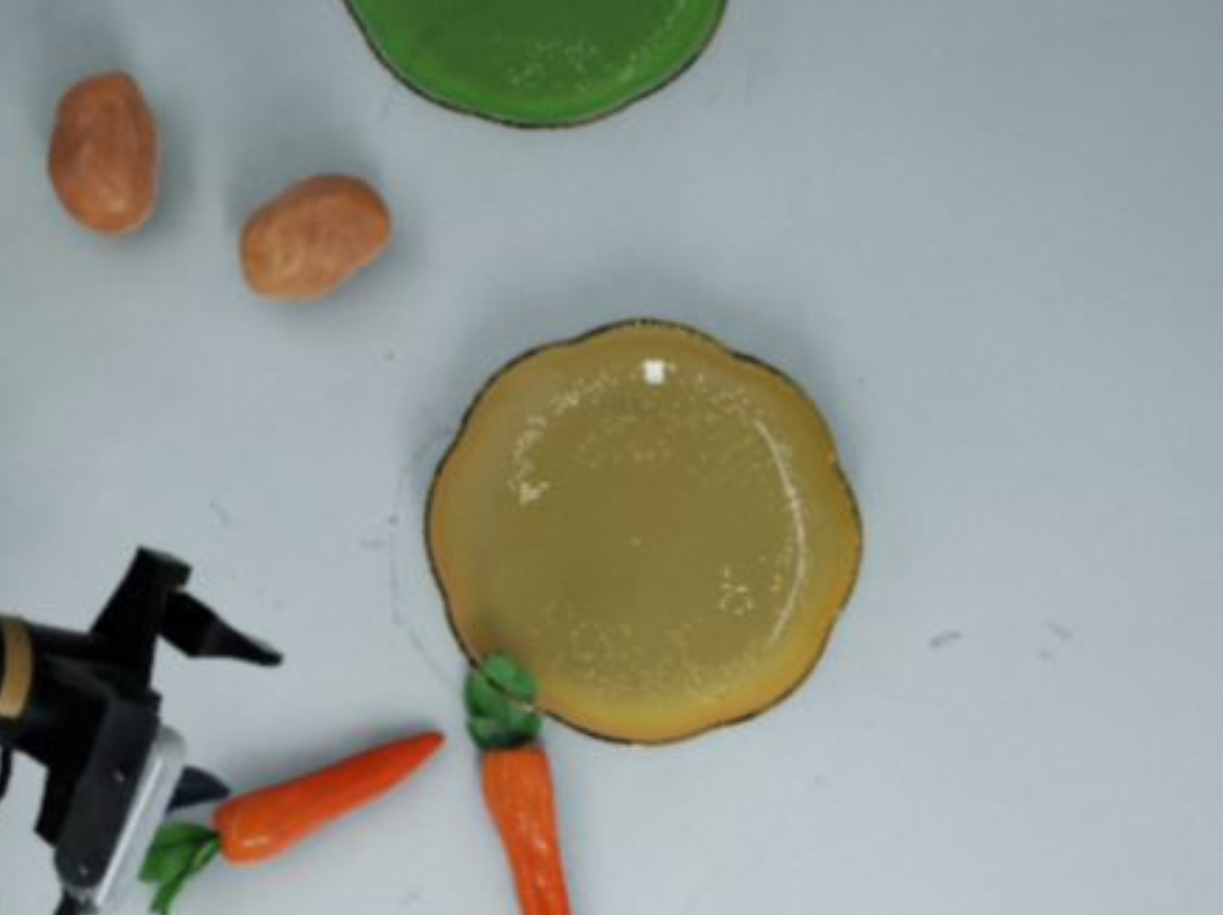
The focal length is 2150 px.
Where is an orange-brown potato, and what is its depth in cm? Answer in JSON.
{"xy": [317, 250], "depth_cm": 123.2}
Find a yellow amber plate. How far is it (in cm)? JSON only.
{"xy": [723, 527], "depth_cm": 126.4}
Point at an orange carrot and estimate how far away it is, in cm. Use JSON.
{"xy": [499, 726], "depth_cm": 122.4}
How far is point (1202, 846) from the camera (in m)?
1.245
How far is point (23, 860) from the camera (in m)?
1.226
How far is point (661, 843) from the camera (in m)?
1.237
